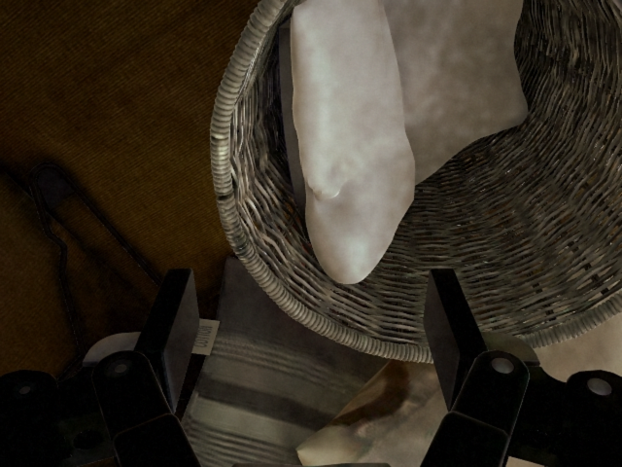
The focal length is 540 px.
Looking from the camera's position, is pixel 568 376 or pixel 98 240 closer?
pixel 568 376

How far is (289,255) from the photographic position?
35.7 centimetres

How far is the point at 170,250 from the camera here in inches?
25.54

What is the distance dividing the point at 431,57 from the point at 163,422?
331mm

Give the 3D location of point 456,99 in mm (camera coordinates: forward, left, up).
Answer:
(404, -109, 100)

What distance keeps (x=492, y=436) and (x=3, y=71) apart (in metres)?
0.596

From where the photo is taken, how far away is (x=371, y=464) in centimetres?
10.0

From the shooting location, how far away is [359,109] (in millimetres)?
313

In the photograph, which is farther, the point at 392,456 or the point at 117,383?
the point at 392,456

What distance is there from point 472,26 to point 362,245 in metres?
0.177

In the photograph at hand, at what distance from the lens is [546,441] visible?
0.118 metres

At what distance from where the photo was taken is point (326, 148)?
0.310 m

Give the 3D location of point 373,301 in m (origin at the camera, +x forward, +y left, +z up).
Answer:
(0.392, -0.045, -0.049)

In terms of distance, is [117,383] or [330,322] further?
[330,322]

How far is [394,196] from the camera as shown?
372mm

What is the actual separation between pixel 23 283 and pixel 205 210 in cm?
20.2

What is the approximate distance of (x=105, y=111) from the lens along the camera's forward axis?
553mm
